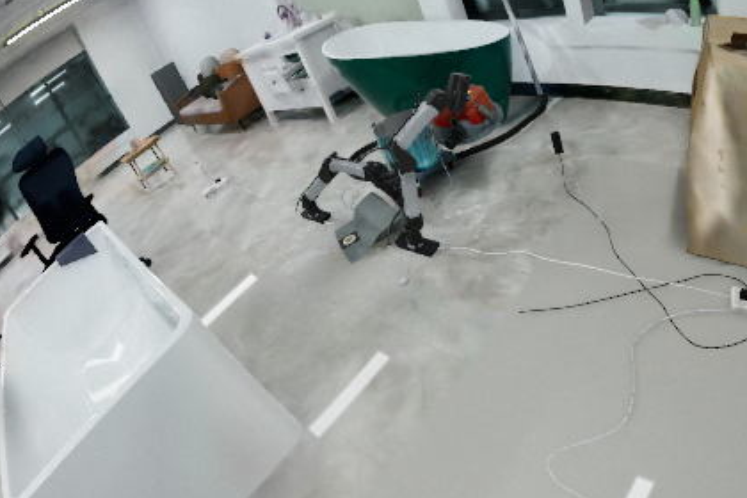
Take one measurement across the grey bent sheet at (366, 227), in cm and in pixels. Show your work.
Physical span ~ 28.7 cm
Endpoints: (343, 251), (389, 205)
Span in pixels = sqrt((389 - 343)**2 + (251 - 205)**2) = 65 px
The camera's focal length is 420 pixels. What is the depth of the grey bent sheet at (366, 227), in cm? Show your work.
Distance = focal length * physical span / span in pixels = 420 * 28.7 / 65 = 185.4 cm
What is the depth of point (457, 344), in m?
1.262
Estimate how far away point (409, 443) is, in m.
1.050
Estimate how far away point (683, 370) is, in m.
0.877
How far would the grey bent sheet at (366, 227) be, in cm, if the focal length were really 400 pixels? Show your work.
Distance = focal length * physical span / span in pixels = 400 * 28.7 / 65 = 176.6 cm
